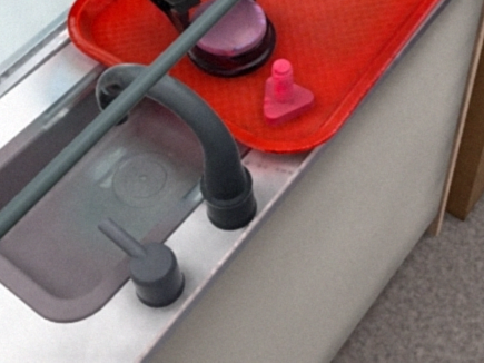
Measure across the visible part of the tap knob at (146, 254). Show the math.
Real size ≈ 3.1 cm
Endpoints: (128, 266), (165, 244)
Apparent size = √((165 − 128)² + (266 − 244)²) = 43 px
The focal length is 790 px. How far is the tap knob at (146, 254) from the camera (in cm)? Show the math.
Depth = focal length × real size / apparent size = 790 × 3.1 / 43 = 57.0 cm
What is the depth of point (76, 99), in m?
0.726
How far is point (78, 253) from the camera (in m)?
0.698
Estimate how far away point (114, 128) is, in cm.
77.6
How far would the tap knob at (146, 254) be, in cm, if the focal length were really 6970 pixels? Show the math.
Depth = focal length × real size / apparent size = 6970 × 3.1 / 43 = 502.5 cm
